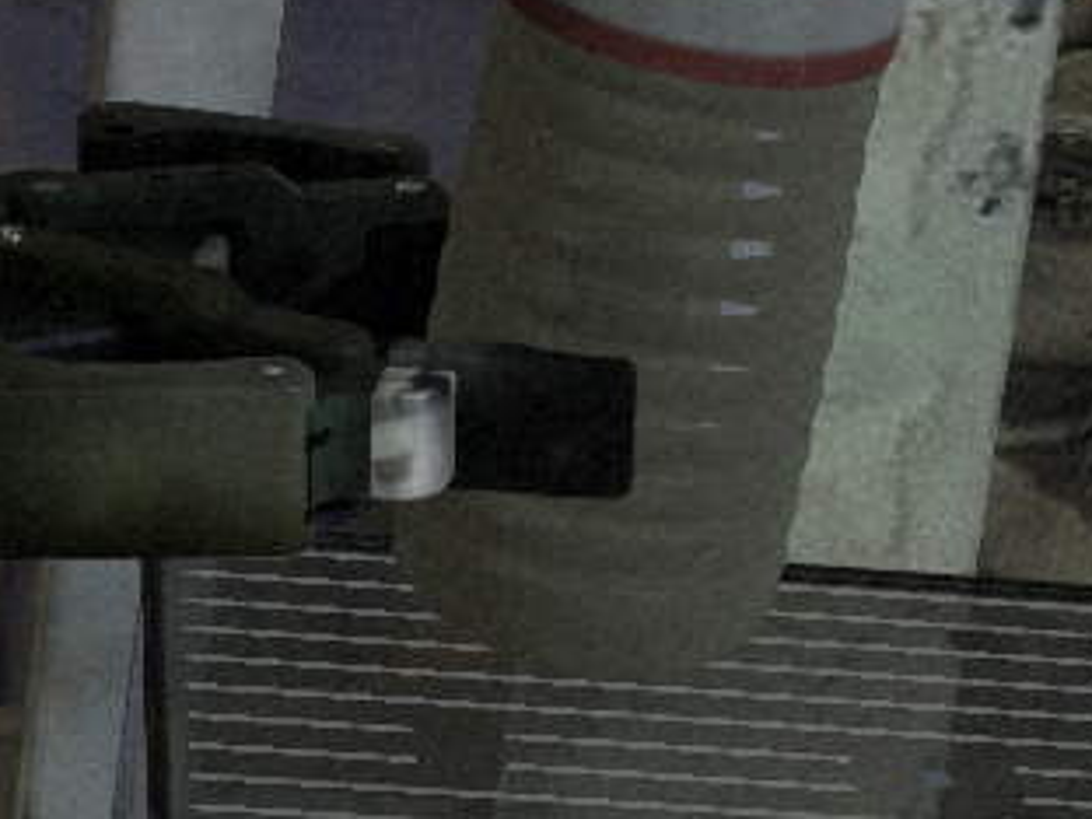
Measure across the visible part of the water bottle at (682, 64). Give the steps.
Actual span ≈ 5.9 cm
Edge pixels: (490, 26), (878, 104)
Span in the image = √((878 − 490)² + (104 − 26)²) = 396 px
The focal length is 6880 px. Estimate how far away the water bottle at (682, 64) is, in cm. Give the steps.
Depth = focal length × actual span ÷ span in the image = 6880 × 5.9 ÷ 396 = 102.5 cm
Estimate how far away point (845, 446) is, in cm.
127.8
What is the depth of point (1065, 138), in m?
1.504
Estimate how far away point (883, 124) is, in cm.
125.5
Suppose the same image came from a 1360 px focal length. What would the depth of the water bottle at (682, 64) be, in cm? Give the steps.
Depth = focal length × actual span ÷ span in the image = 1360 × 5.9 ÷ 396 = 20.3 cm
